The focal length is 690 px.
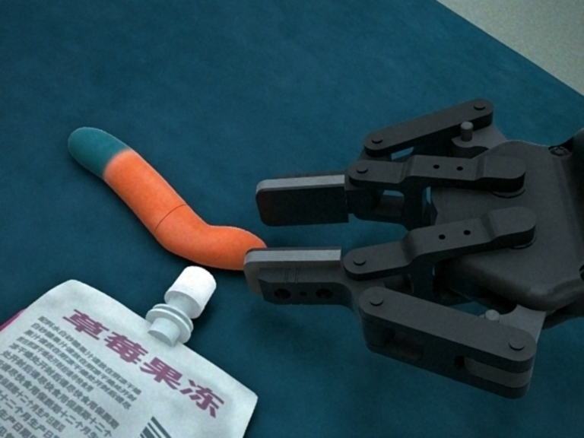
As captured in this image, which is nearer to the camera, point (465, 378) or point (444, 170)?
point (465, 378)

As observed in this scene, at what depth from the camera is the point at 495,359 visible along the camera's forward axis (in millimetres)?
218

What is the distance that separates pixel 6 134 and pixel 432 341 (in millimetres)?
200

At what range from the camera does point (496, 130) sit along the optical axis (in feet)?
0.97

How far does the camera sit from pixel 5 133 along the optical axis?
0.30 m

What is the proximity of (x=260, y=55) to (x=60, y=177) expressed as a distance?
15.7cm

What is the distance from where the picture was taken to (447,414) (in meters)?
0.28

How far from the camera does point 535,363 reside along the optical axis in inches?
12.66

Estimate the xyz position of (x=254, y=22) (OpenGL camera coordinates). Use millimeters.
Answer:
(-23, 121, -425)

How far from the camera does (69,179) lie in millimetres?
296

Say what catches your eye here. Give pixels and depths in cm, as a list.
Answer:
- orange bent stick [124, 166]: 29.0 cm

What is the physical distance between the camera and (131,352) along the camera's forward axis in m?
0.24

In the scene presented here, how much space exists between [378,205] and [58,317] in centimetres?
13.7

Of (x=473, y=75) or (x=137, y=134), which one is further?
(x=473, y=75)

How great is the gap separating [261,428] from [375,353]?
0.06 meters

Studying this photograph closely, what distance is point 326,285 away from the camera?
253 millimetres

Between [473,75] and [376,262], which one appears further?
[473,75]

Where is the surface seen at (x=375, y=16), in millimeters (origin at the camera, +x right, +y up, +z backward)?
(58, 142, -483)
